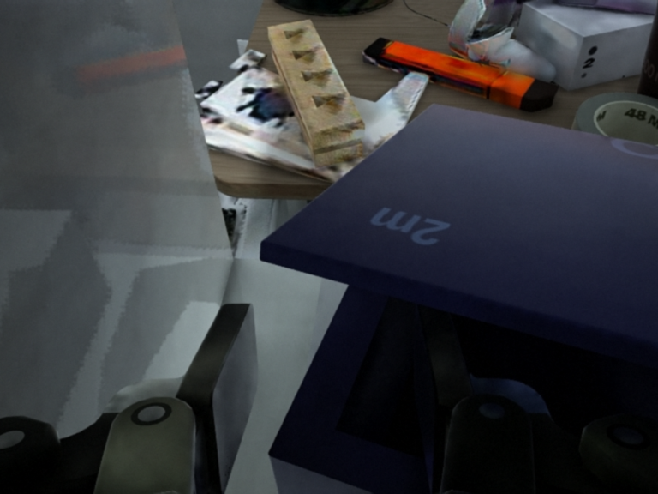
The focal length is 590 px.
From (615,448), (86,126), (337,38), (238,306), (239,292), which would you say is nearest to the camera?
(615,448)

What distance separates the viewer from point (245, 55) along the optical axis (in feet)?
2.433

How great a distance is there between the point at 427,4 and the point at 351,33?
139 mm

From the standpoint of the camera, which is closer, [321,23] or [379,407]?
[379,407]

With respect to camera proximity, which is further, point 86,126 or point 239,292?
point 239,292

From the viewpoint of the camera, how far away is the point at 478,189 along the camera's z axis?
12.6cm

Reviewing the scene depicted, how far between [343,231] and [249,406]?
0.169 ft

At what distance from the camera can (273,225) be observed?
1.038 m

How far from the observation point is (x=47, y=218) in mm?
181

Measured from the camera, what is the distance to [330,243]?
9.4 cm

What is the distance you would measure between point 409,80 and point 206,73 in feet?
2.202

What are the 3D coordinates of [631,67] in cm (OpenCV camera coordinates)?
(35.9, -21.4, 68.1)

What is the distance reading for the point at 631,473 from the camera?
7.5 centimetres

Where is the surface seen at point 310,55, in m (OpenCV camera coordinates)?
(-0.020, -0.213, 0.656)

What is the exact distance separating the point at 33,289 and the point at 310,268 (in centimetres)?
11.9

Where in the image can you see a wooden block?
[290, 44]

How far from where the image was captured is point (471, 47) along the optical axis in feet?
2.197

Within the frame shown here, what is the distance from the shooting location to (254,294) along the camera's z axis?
379mm
